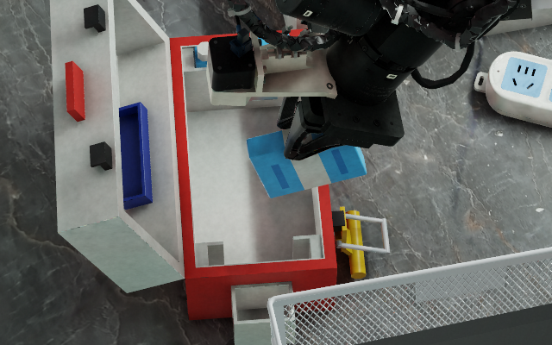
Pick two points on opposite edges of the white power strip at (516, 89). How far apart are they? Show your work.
True span ≈ 5.7 cm
Edge pixels: (510, 117), (525, 53)
Span in pixels = √((525 − 510)² + (117 − 53)²) = 66 px
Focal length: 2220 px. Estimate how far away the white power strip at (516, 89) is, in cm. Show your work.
Depth = focal length × true span / span in pixels = 2220 × 5.7 / 66 = 191.7 cm
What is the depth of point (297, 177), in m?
1.737
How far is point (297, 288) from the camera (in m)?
1.791
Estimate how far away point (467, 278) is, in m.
1.421
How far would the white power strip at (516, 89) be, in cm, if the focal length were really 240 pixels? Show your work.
Depth = focal length × true span / span in pixels = 240 × 5.7 / 66 = 20.7 cm
